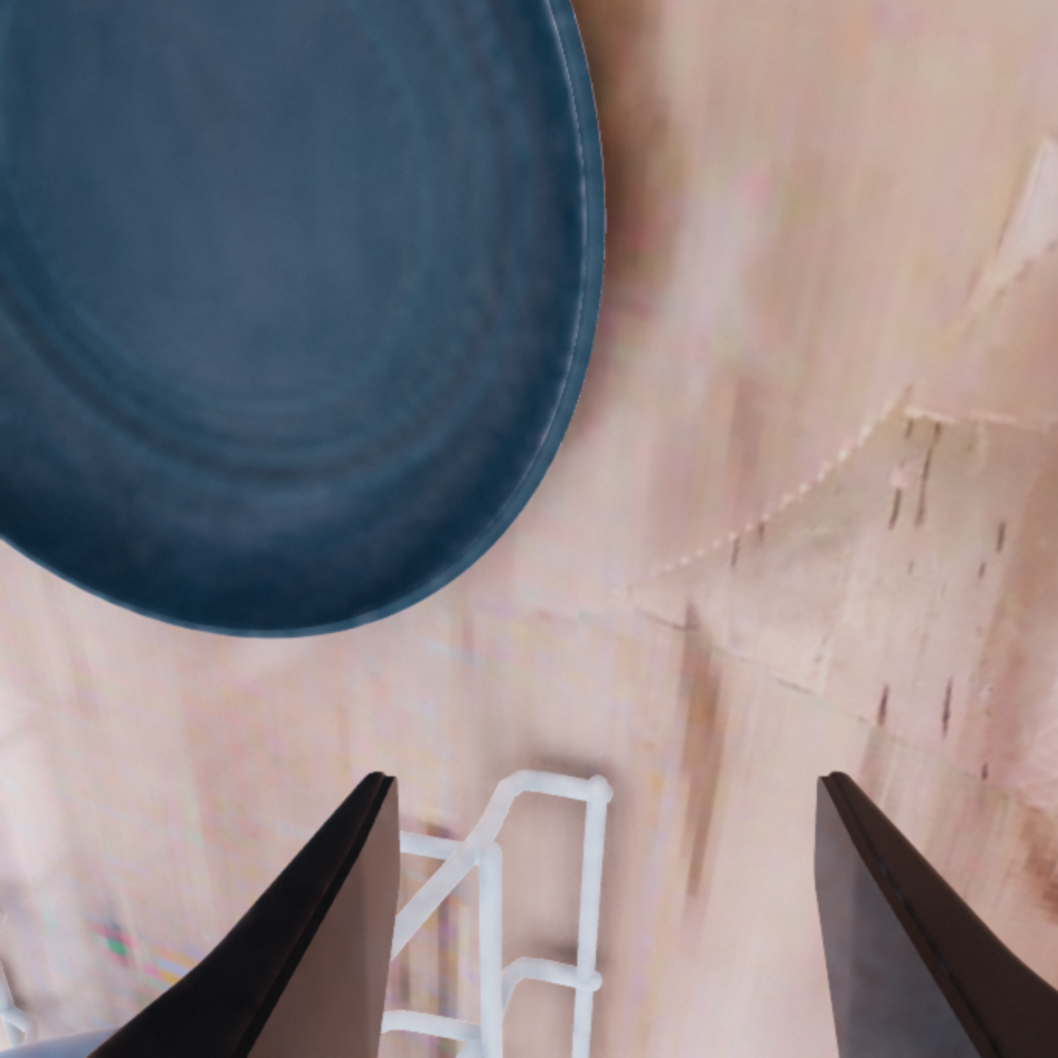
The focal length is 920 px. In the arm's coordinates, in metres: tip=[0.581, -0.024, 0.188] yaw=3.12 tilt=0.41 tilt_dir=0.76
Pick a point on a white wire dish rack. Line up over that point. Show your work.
White wire dish rack: at (476, 851)
Spot straight below the gripper: (758, 428)
Error right in the picture: about -0.052 m
Error up in the picture: about -0.098 m
Picture right, in the arm's axes = (cos(yaw), sin(yaw)) = (cos(3.12), sin(3.12)) = (-1.000, 0.022)
Picture up, in the arm's axes = (-sin(yaw), cos(yaw)) = (-0.022, -1.000)
Move = error right * picture right + error up * picture up = -0.052 * (-1.000, 0.022) + (-0.098) * (-0.022, -1.000) = (0.054, 0.097) m
New position = tip + move = (0.581, -0.024) + (0.054, 0.097) = (0.635, 0.073) m
Distance to move = sqrt(0.054^2 + 0.097^2) = 0.111 m
Lined up before the move (within 0.02 m)? 0.111 >= 0.02, so no
